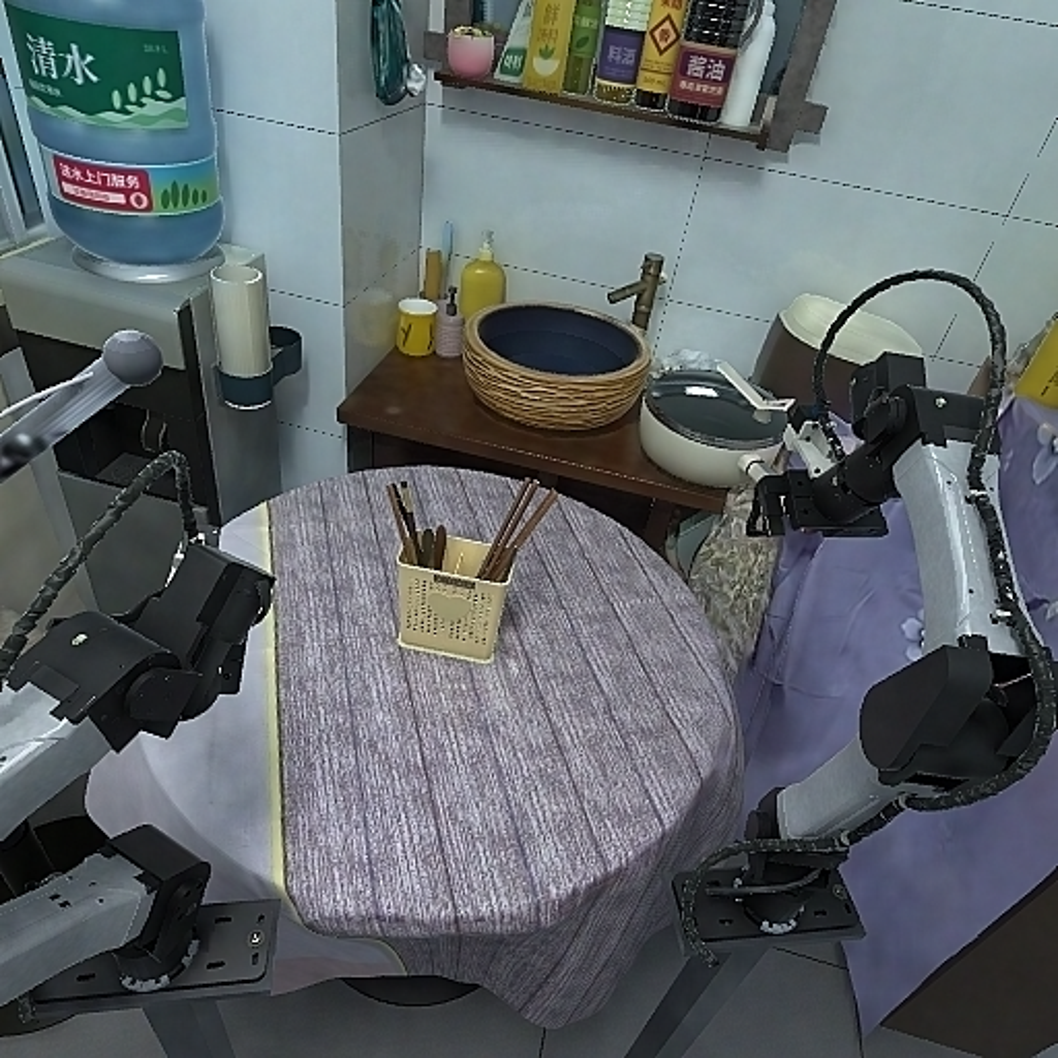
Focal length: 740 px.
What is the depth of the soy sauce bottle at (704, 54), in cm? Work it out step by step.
Actual size ≈ 11.0 cm
Edge pixels: (678, 48), (737, 63)
Size in pixels = √((737 - 678)² + (63 - 48)²) = 61 px
Depth = focal length · actual size / size in pixels = 740 · 11.0 / 61 = 133.4 cm
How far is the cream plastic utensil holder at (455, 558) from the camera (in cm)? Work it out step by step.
Actual size ≈ 13.8 cm
Edge pixels: (399, 586), (503, 607)
Size in pixels = √((503 - 399)² + (607 - 586)²) = 106 px
Depth = focal length · actual size / size in pixels = 740 · 13.8 / 106 = 96.3 cm
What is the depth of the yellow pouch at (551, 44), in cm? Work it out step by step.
Actual size ≈ 7.7 cm
Edge pixels: (529, 41), (568, 47)
Size in pixels = √((568 - 529)² + (47 - 41)²) = 39 px
Depth = focal length · actual size / size in pixels = 740 · 7.7 / 39 = 146.1 cm
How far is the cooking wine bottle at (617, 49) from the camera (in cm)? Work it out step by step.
Actual size ≈ 7.8 cm
Edge pixels: (601, 46), (642, 54)
Size in pixels = √((642 - 601)² + (54 - 46)²) = 42 px
Depth = focal length · actual size / size in pixels = 740 · 7.8 / 42 = 137.4 cm
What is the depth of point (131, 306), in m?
1.202
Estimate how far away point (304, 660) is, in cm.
99.0
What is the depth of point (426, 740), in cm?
91.9
